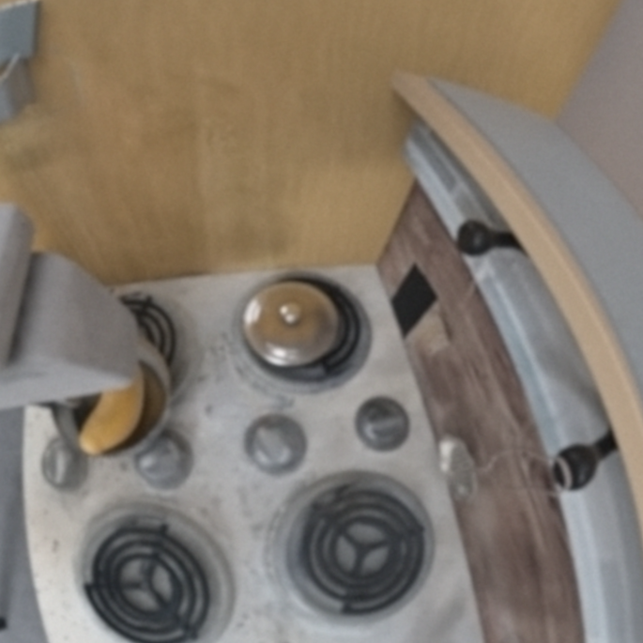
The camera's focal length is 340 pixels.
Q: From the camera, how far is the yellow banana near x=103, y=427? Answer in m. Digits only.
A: 0.176
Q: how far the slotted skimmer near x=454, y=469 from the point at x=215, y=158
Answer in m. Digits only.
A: 0.283
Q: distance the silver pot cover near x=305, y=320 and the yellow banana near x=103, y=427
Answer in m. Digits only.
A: 0.180
